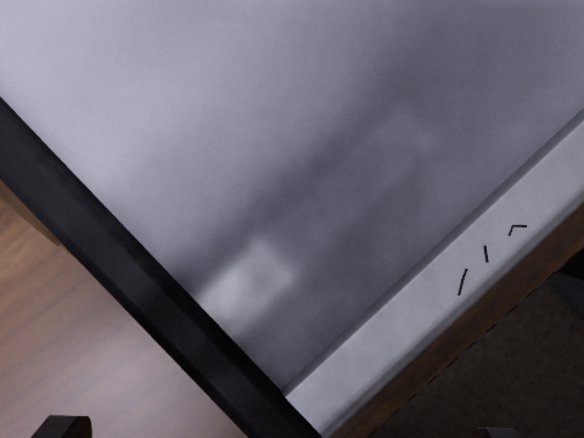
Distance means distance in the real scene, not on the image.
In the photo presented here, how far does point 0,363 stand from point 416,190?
5.68 inches

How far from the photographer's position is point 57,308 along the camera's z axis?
0.243m

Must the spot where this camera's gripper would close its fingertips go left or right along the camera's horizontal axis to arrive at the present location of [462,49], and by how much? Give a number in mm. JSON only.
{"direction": "right", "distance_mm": 38}

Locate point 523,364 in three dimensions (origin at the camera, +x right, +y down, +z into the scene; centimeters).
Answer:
(32.2, 20.2, 112.5)

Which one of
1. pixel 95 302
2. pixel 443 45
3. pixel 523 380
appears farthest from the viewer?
pixel 523 380

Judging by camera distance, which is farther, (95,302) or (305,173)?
(95,302)

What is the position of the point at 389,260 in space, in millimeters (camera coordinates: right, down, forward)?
(21, 9, 170)

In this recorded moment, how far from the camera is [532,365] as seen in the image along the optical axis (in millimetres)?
1125

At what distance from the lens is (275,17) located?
167mm

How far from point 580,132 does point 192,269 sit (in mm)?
85

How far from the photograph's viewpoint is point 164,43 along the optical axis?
0.167 metres

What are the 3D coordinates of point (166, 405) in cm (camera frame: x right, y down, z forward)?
(-3.8, 5.6, 24.4)

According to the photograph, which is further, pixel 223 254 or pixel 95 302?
pixel 95 302

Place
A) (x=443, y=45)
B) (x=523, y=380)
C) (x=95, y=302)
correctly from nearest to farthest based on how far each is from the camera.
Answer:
(x=443, y=45), (x=95, y=302), (x=523, y=380)

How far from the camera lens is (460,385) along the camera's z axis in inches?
44.34

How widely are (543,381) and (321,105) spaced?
1.048 m

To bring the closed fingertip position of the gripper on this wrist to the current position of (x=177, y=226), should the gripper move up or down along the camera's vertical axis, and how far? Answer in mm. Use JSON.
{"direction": "up", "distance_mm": 45}

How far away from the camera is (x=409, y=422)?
112.9 centimetres

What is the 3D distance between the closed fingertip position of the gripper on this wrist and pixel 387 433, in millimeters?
1021

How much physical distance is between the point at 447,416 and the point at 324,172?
102.3 centimetres

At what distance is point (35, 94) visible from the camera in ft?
0.550

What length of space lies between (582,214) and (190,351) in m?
0.133

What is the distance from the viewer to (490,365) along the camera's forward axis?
1.125 meters

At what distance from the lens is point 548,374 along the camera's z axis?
1126 millimetres

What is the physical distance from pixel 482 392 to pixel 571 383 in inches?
4.88

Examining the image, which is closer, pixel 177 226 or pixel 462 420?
pixel 177 226

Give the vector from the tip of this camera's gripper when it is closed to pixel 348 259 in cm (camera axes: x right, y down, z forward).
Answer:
(1.4, -3.8, 2.0)
